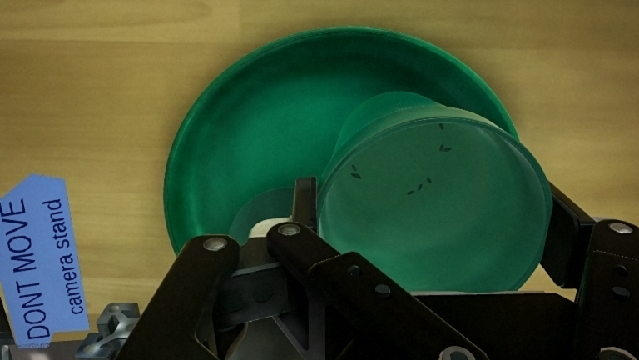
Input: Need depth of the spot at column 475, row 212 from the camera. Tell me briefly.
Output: I'd estimate 18.5 centimeters.
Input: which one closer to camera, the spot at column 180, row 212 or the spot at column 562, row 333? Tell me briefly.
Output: The spot at column 562, row 333 is in front.
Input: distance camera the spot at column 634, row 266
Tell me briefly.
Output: 9.5 centimeters.
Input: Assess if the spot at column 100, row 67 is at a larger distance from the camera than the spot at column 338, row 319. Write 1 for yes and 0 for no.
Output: 1
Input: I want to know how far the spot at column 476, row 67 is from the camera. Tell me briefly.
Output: Roughly 22.9 centimeters.
